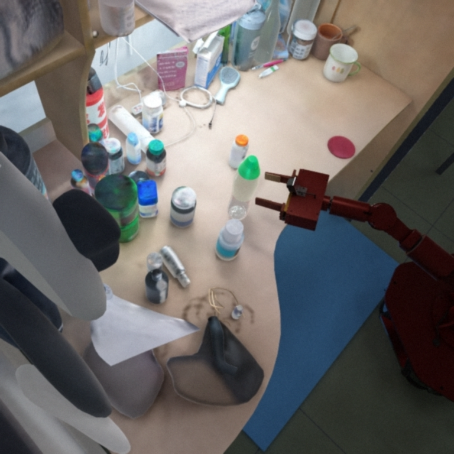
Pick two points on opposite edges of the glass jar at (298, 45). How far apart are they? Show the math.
Actual span ≈ 8.7 cm
Endpoints: (287, 41), (310, 50)
Span in pixels = √((310 − 287)² + (50 − 41)²) = 25 px
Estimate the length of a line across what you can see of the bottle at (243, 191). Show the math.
Actual span ≈ 5.6 cm
Endpoints: (232, 188), (254, 194)
Span in pixels = √((254 − 232)² + (194 − 188)²) = 23 px
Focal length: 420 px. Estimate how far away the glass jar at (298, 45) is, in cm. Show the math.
Depth = focal length × actual span / span in pixels = 420 × 8.7 / 25 = 146.2 cm
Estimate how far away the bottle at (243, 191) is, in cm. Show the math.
Depth = focal length × actual span / span in pixels = 420 × 5.6 / 23 = 102.3 cm
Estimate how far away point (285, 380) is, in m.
1.69
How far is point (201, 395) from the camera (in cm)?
80.6
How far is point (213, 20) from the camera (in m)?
0.84
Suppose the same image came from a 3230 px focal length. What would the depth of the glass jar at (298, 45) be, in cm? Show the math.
Depth = focal length × actual span / span in pixels = 3230 × 8.7 / 25 = 1124.0 cm
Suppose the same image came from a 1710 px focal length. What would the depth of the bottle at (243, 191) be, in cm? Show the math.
Depth = focal length × actual span / span in pixels = 1710 × 5.6 / 23 = 416.3 cm
